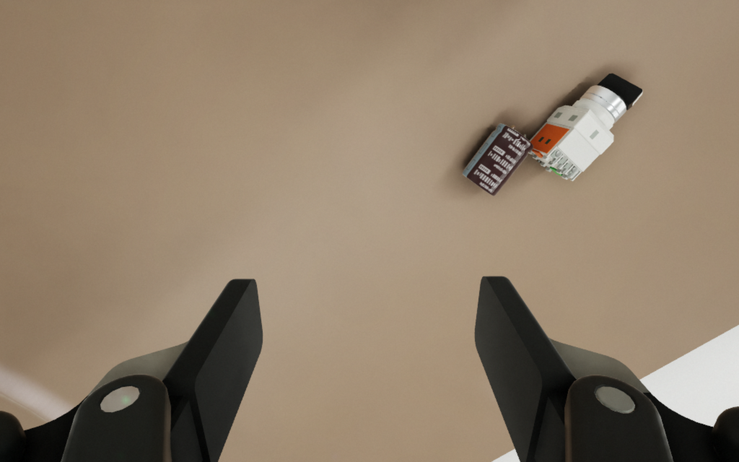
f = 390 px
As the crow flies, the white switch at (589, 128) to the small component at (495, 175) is 6.6 cm.
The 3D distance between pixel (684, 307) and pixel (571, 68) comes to 24.0 cm.
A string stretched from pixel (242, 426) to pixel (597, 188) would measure 38.4 cm.
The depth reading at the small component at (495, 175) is 27.0 cm.
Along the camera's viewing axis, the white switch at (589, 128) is 25.4 cm out.
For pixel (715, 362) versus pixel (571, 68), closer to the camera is pixel (571, 68).
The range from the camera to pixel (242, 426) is 37.7 cm.
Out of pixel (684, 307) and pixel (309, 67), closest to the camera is pixel (309, 67).
